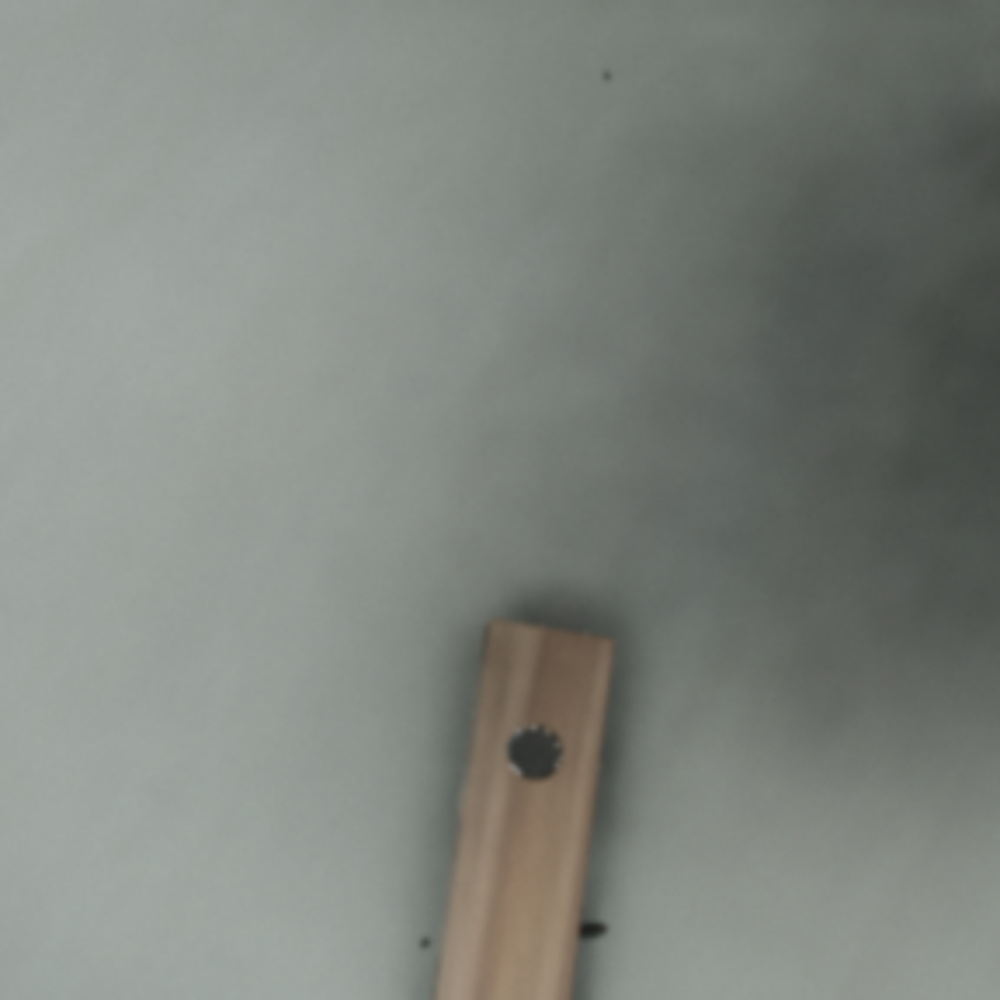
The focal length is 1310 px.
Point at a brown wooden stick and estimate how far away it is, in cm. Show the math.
Position in the image: (494, 942)
Edge pixels: (458, 807), (589, 826)
Apparent size = √((589 - 458)² + (826 - 807)²) = 132 px
Physical size ≈ 1.8 cm
Depth = focal length × physical size / apparent size = 1310 × 1.8 / 132 = 17.9 cm
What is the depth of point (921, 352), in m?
0.203
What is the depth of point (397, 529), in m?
0.195
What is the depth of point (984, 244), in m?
0.207
